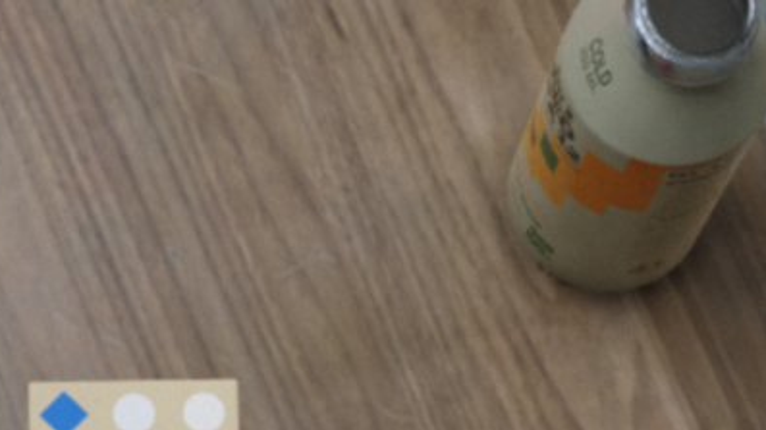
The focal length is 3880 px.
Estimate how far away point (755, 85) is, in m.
1.147
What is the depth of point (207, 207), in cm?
127.9
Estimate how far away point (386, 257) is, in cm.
127.9
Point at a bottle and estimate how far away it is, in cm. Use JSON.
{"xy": [589, 201], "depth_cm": 120.1}
